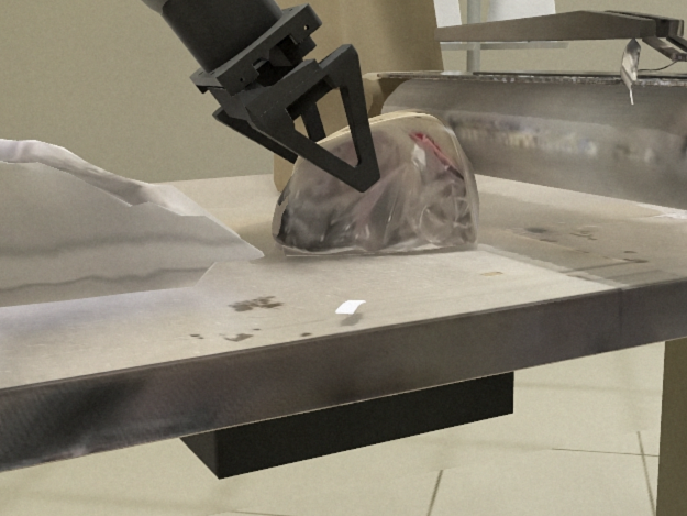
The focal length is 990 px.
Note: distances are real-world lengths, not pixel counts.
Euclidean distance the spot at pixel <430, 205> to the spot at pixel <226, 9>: 164 mm
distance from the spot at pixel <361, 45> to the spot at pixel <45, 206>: 303 mm
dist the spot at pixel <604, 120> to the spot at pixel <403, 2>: 260 mm
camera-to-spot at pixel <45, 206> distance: 459 mm
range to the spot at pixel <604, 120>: 490 mm
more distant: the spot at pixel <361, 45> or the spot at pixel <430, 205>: the spot at pixel <361, 45>
